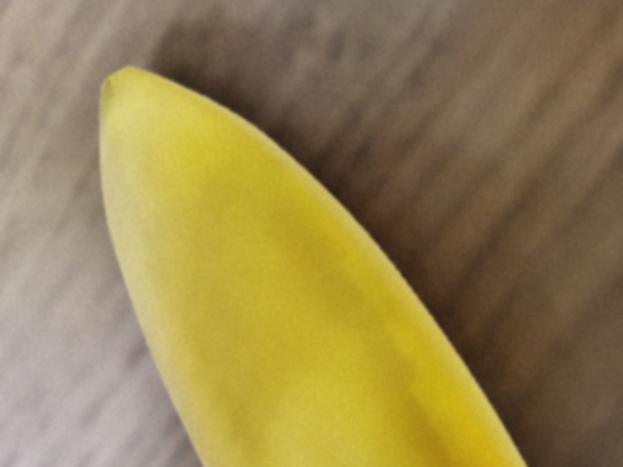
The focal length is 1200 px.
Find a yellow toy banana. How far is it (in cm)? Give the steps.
Position in the image: (293, 329)
Edge pixels: (170, 396), (399, 274)
Span in the image = sqrt((399 - 170)^2 + (396 - 274)^2) = 259 px
Physical span: about 3.0 cm
Distance from the camera = focal length * physical span / span in the image = 1200 * 3.0 / 259 = 13.9 cm
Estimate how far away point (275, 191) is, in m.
0.14
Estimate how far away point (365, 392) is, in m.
0.13
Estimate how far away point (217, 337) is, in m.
0.13
